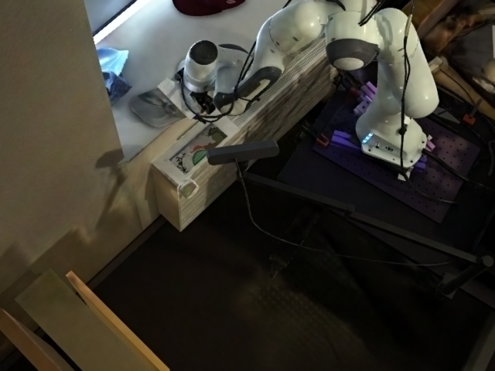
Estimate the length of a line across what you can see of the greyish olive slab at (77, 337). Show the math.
Real span ≈ 13.0 cm
Edge pixels: (64, 352), (98, 317)
Apparent span = √((98 − 64)² + (352 − 317)²) = 49 px
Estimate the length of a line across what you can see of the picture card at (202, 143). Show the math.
Real span ≈ 19.7 cm
Edge pixels: (177, 167), (219, 129)
Apparent span = √((219 − 177)² + (167 − 129)²) = 57 px
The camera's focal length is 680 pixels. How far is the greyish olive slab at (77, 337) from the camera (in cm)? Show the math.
Distance = focal length × real span ÷ apparent span = 680 × 13.0 ÷ 49 = 180.4 cm
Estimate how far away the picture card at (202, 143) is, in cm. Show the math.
Distance = focal length × real span ÷ apparent span = 680 × 19.7 ÷ 57 = 235.0 cm
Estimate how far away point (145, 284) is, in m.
2.69
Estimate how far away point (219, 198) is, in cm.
284.9
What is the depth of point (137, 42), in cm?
219.2
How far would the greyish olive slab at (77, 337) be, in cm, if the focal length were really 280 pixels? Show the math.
Distance = focal length × real span ÷ apparent span = 280 × 13.0 ÷ 49 = 74.3 cm
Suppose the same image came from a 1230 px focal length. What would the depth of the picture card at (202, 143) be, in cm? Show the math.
Distance = focal length × real span ÷ apparent span = 1230 × 19.7 ÷ 57 = 425.1 cm
